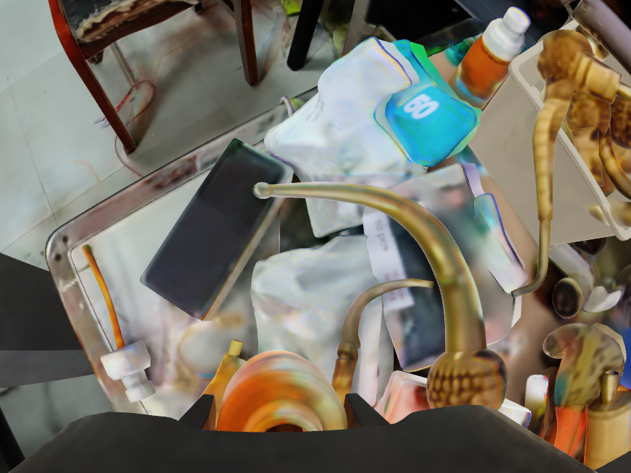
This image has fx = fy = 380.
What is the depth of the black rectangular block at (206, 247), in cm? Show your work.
Actual size: about 12.8 cm
Opposite edges: (172, 303), (266, 154)
Apparent size = sqrt((266 - 172)^2 + (303 - 154)^2) = 176 px
Depth = focal length * actual size / apparent size = 380 * 12.8 / 176 = 27.6 cm
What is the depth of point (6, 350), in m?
0.316
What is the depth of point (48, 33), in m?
1.265
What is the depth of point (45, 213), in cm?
100.5
